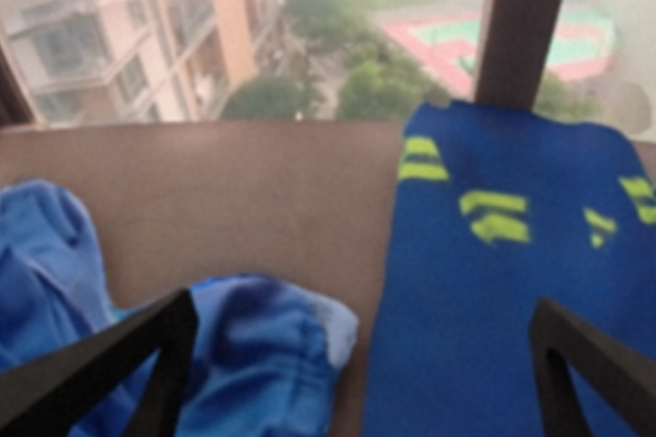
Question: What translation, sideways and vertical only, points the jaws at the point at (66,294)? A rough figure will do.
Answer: 0.22 m to the left / 0.09 m down.

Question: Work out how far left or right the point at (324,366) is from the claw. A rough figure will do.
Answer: 0.03 m to the left.

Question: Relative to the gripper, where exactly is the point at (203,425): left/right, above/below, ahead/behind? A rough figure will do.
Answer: 0.10 m to the left / 0.14 m down / 0.03 m forward.

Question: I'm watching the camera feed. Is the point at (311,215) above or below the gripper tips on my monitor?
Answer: Above.

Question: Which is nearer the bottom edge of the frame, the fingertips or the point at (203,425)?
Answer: The point at (203,425).

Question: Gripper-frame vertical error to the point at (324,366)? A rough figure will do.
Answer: 0.14 m down.

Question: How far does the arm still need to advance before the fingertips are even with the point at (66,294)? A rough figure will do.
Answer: 0.09 m.

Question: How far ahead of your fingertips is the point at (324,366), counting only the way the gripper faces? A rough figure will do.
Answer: 0.09 m.

